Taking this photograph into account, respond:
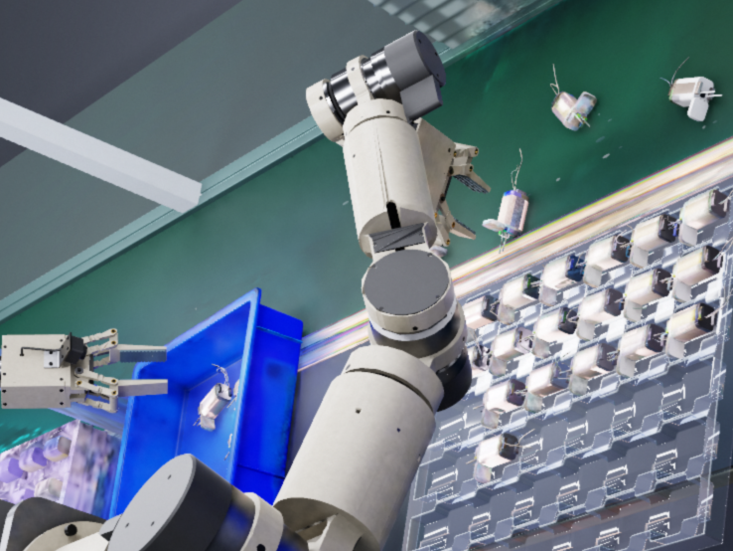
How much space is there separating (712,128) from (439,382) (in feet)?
1.493

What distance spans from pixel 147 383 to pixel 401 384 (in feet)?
2.999

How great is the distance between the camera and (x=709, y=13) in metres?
2.560

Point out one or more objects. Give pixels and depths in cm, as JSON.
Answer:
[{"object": "whitish cylindrical component", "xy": [569, 114], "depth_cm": 267.8}, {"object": "white component", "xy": [546, 383], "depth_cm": 251.3}]

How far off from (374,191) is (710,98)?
1.379ft

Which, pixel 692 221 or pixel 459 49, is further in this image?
pixel 459 49

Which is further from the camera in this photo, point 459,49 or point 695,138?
point 459,49

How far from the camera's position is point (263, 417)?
2966 millimetres

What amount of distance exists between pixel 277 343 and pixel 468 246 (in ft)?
1.048

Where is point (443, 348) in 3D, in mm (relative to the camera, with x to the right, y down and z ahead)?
(66, 63, 2223)

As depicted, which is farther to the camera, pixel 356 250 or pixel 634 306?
pixel 356 250

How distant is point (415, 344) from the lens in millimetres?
2206

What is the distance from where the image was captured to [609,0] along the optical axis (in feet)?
8.968

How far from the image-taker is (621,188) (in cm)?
256.8

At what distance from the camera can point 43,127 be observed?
333.4 centimetres

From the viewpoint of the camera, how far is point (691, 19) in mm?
2584

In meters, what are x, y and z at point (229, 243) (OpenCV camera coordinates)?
(-0.176, -0.042, 3.326)

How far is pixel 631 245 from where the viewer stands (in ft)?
8.222
